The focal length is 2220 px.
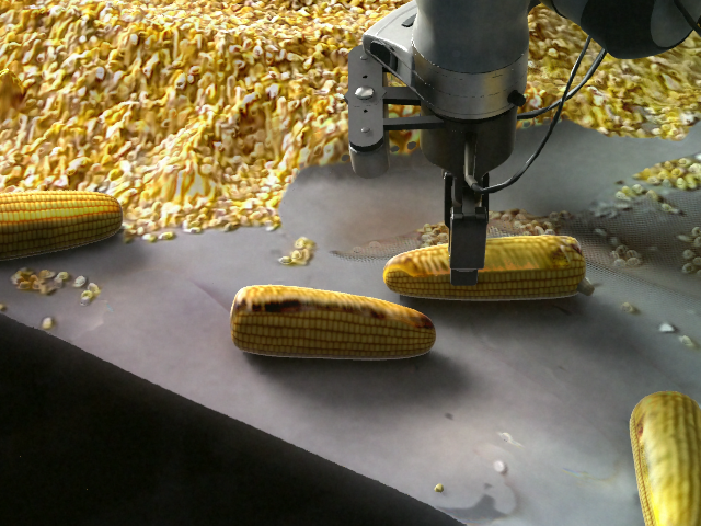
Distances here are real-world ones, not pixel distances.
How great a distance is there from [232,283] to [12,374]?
0.679 ft

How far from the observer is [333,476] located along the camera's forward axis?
65.99 inches

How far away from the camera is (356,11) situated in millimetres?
2129

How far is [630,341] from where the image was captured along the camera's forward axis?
1806 mm

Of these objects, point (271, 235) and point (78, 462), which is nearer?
point (78, 462)

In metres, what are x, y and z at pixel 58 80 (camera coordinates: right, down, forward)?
(-0.268, -0.167, 2.034)

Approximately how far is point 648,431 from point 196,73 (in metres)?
0.605

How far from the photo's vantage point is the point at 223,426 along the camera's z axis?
5.642 ft

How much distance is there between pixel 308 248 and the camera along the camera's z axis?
1.903 meters

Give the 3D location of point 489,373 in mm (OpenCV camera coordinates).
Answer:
(111, 88, 1771)

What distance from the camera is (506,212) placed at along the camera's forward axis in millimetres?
1948

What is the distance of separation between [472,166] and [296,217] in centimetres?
30.8

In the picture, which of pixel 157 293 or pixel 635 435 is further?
pixel 157 293

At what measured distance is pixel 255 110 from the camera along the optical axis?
6.596ft

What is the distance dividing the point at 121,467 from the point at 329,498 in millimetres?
162

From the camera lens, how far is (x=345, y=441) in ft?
5.600

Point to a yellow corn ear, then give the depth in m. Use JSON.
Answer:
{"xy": [336, 326], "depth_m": 1.755}

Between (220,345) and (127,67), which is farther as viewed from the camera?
(127,67)
